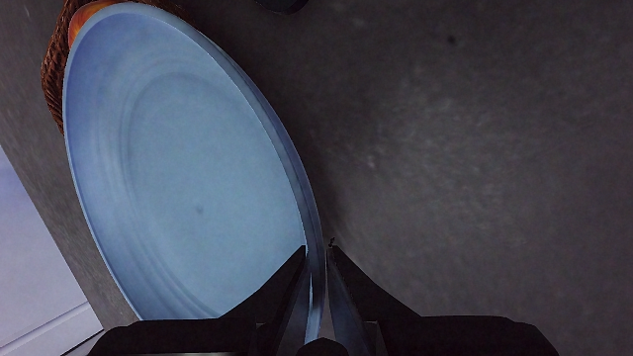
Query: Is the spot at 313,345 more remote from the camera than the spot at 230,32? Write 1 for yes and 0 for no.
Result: 0
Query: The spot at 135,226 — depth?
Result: 234 mm or so.
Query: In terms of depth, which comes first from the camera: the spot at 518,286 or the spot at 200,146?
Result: Closer: the spot at 200,146
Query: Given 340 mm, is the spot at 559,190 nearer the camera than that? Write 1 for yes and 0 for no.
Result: 1
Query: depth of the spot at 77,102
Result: Roughly 194 mm from the viewpoint.
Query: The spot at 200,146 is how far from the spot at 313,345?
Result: Approximately 124 mm.
